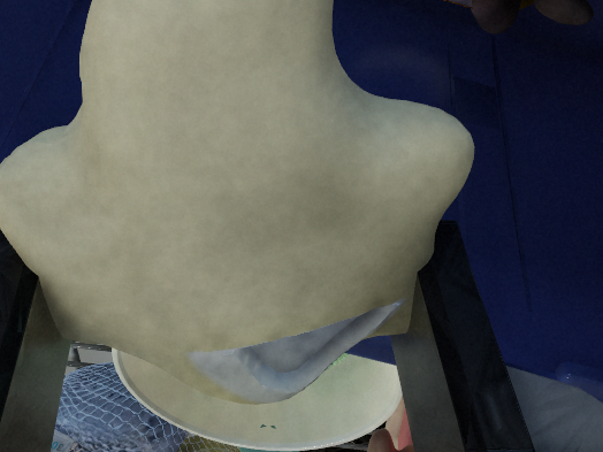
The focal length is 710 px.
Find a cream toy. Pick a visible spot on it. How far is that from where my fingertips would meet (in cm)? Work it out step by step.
Where the fingertips would meet: at (231, 250), depth: about 11.1 cm
Cream toy: at (207, 66), depth: about 7.1 cm
Ahead = object depth - fingertip depth = 7.1 - 11.1 = -4.0 cm
Right of the fingertips: about -0.2 cm
Down from the fingertips: about -2.1 cm
Total distance = sqrt(ahead^2 + right^2 + down^2) = sqrt((-4.0)^2 + (-0.2)^2 + (-2.1)^2) = 4.5 cm
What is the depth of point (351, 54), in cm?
22.4
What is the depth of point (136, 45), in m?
0.070
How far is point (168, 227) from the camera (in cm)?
8.0
